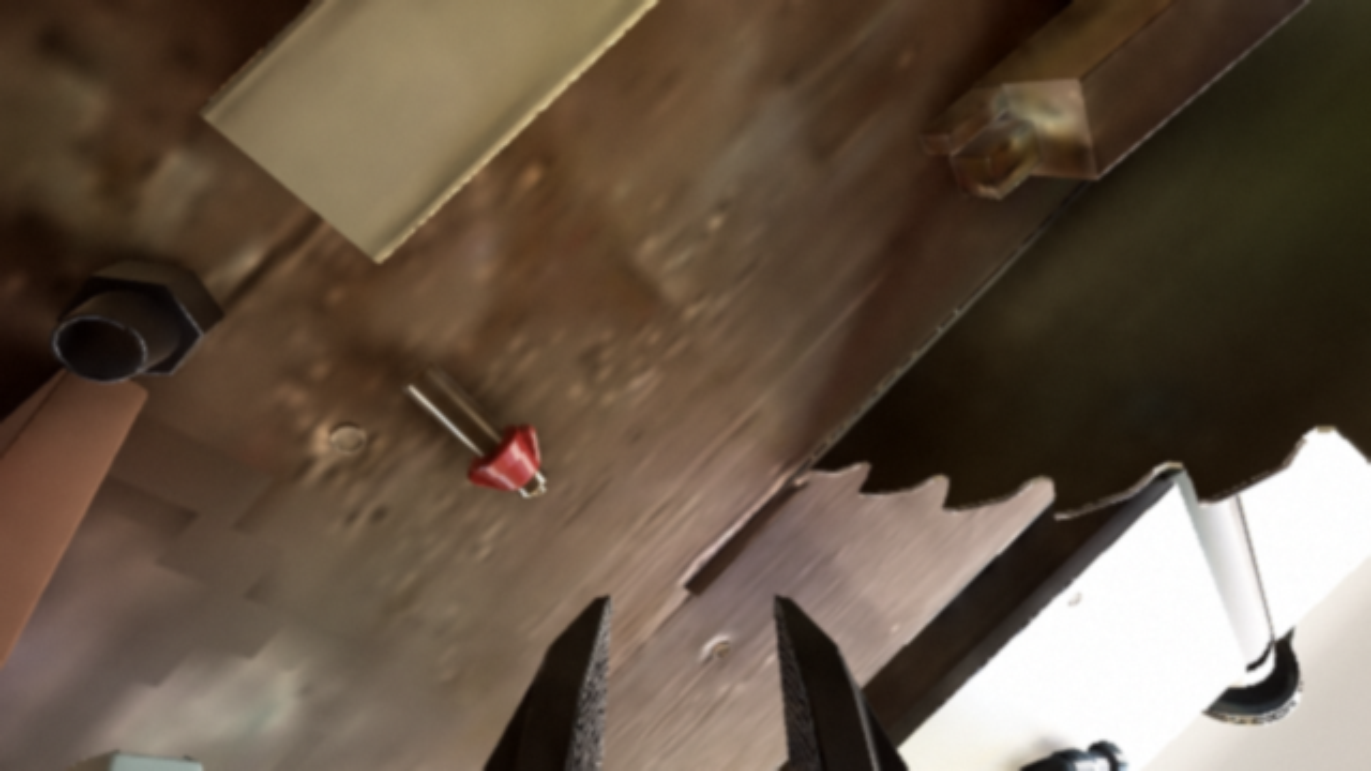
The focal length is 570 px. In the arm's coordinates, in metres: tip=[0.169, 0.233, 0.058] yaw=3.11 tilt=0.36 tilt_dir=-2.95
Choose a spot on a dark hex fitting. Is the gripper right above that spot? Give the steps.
Dark hex fitting: at (110, 345)
Where the gripper would land: (594, 415)
Gap right in the image: about -0.109 m
Gap up in the image: about 0.045 m
Image right, in the arm's axes = (cos(yaw), sin(yaw)) = (cos(3.11), sin(3.11)) = (-1.000, 0.032)
Image up, in the arm's axes = (-sin(yaw), cos(yaw)) = (-0.032, -1.000)
Move = gap right * image right + gap up * image up = -0.109 * (-1.000, 0.032) + 0.045 * (-0.032, -1.000) = (0.108, -0.048) m
Target = tip + move = (0.169, 0.233) + (0.108, -0.048) = (0.277, 0.185) m
Distance to move = sqrt(0.108^2 + (-0.048)^2) = 0.118 m
Lined up (within 0.02 m)? 0.118 >= 0.02, so no
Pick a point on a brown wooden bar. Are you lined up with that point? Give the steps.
Brown wooden bar: at (1102, 106)
Where the gripper would land: (594, 415)
Gap right in the image: about 0.146 m
Gap up in the image: about 0.095 m
Image right, in the arm's axes = (cos(yaw), sin(yaw)) = (cos(3.11), sin(3.11)) = (-1.000, 0.032)
Image up, in the arm's axes = (-sin(yaw), cos(yaw)) = (-0.032, -1.000)
Move = gap right * image right + gap up * image up = 0.146 * (-1.000, 0.032) + 0.095 * (-0.032, -1.000) = (-0.149, -0.090) m
Target = tip + move = (0.169, 0.233) + (-0.149, -0.090) = (0.020, 0.143) m
Distance to move = sqrt((-0.149)^2 + (-0.090)^2) = 0.174 m
Lined up (within 0.02 m)? 0.174 >= 0.02, so no
